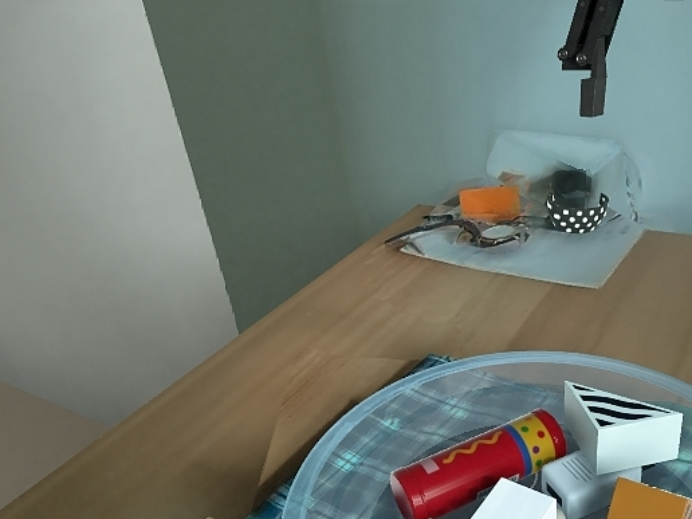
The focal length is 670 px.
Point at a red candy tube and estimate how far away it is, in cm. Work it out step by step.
Location: (478, 468)
Edge pixels: (397, 504), (560, 426)
Apparent span = sqrt((560 - 397)^2 + (504 - 426)^2) = 181 px
Actual span ≈ 9.1 cm
Distance from the camera = focal length * actual span / apparent span = 670 * 9.1 / 181 = 33.7 cm
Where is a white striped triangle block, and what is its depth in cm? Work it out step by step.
Location: (597, 423)
Edge pixels: (564, 422), (677, 454)
Apparent span = sqrt((677 - 564)^2 + (454 - 422)^2) = 117 px
Actual span ≈ 5.6 cm
Distance from the camera = focal length * actual span / apparent span = 670 * 5.6 / 117 = 32.1 cm
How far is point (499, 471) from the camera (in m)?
0.326
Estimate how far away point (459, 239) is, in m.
0.605
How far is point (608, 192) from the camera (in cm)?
62.9
